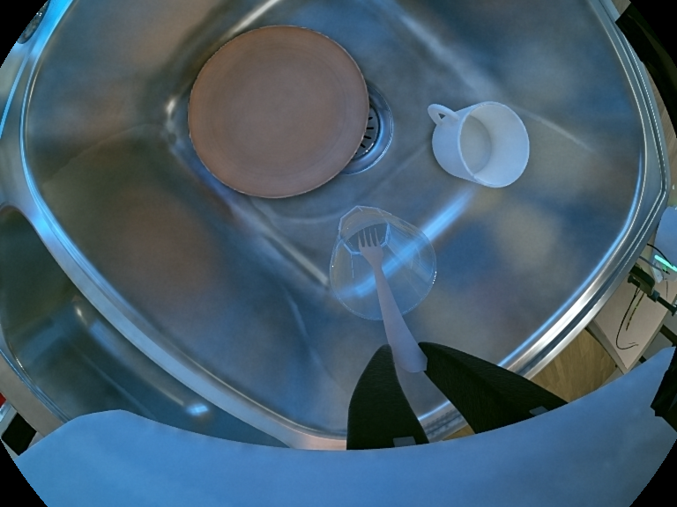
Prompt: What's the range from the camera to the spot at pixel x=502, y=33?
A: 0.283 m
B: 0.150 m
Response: B: 0.150 m

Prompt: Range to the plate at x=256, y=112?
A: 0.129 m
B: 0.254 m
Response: B: 0.254 m

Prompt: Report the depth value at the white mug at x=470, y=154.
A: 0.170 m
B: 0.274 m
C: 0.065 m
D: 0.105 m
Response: B: 0.274 m

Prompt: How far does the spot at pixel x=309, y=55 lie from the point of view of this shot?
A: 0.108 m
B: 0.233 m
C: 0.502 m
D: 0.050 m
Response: B: 0.233 m

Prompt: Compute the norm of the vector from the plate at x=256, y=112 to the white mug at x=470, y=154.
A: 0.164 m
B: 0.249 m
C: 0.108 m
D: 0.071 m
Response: B: 0.249 m

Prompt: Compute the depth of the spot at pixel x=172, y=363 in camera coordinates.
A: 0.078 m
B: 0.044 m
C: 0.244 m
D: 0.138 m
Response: D: 0.138 m

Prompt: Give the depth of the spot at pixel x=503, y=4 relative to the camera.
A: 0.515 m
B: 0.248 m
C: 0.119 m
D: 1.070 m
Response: C: 0.119 m

